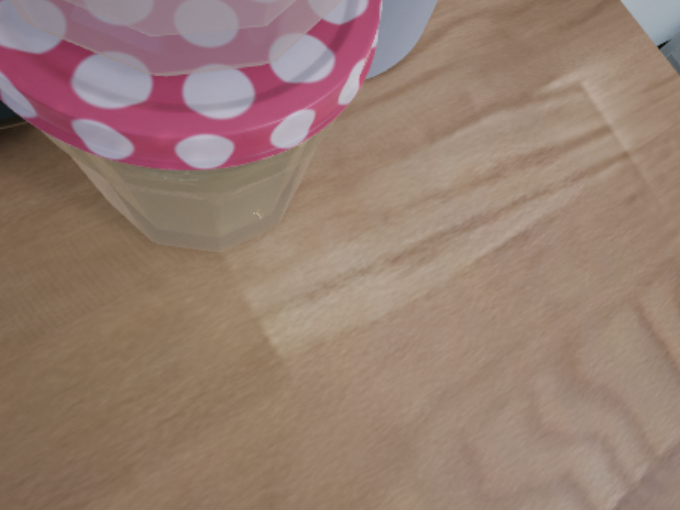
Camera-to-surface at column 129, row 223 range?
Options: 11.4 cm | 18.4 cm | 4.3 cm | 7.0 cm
18.4 cm
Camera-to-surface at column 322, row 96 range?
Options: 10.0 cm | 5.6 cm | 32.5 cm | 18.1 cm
10.0 cm
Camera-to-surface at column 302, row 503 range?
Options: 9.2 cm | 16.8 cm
16.8 cm
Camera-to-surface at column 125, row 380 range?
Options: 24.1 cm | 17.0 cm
17.0 cm
